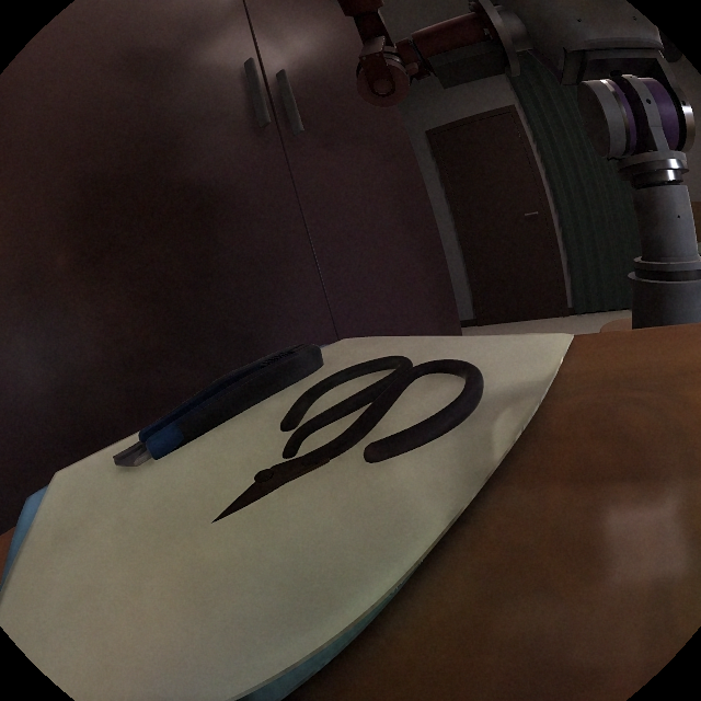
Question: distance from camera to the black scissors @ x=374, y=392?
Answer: 14.8 centimetres

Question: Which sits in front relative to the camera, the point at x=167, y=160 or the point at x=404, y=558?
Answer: the point at x=404, y=558

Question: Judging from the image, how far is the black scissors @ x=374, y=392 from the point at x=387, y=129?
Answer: 106.6 centimetres

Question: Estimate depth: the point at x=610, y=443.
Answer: 7.3 centimetres

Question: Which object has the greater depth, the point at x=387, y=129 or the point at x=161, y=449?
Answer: the point at x=387, y=129

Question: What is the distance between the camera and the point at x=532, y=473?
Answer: 7.8 centimetres

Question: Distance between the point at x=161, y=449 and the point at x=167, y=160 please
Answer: 37.5 centimetres

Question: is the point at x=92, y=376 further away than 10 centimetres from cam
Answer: yes

